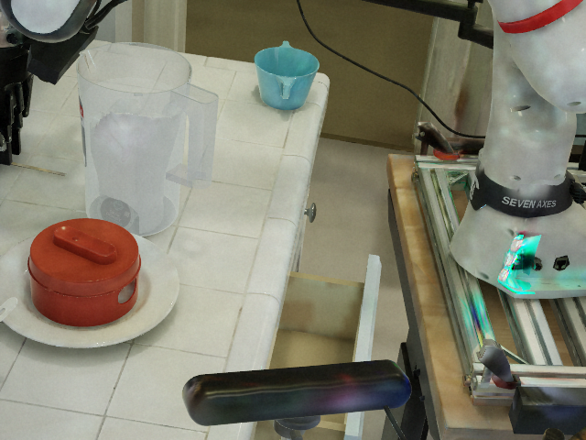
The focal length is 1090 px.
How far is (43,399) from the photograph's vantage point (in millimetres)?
1105

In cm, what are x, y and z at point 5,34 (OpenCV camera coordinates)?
(-34.0, -22.0, 129.6)

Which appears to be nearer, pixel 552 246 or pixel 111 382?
pixel 111 382

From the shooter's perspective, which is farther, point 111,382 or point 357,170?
point 357,170

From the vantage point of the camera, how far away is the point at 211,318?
123.1 centimetres

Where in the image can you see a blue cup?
(297, 68)

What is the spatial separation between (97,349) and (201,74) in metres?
0.643

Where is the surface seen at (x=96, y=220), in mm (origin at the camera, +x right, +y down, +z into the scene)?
(-223, 1, 1241)

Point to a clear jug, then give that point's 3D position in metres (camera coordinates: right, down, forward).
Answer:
(133,183), at (-0.189, -0.043, 1.290)

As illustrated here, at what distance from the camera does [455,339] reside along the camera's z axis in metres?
1.427

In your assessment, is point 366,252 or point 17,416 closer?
point 17,416

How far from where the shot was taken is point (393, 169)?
175.0 cm

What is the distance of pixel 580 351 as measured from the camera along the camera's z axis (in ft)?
4.551

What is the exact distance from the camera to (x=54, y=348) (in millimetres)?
1166

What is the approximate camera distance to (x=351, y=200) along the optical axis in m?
3.125

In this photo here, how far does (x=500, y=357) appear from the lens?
1.279 metres

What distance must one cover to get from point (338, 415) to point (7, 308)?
1.583 ft

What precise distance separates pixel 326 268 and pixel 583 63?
1686 millimetres

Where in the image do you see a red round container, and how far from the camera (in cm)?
(105, 258), 117.4 cm

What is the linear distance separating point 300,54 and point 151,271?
1.757 feet
